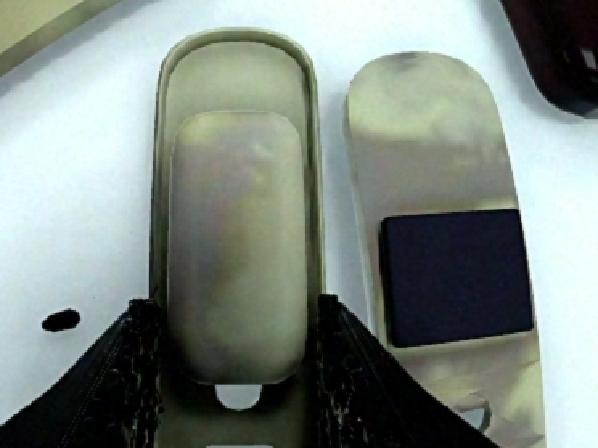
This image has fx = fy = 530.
Measured from the camera, the point at (113, 432) is 6 centimeters away.
The point at (198, 159) appears at a camera distance of 9 centimeters.
In camera coordinates, the point at (245, 154) has a depth of 9 centimeters.
The vector from the point at (103, 382) to the point at (248, 124) has a length of 5 centimeters.
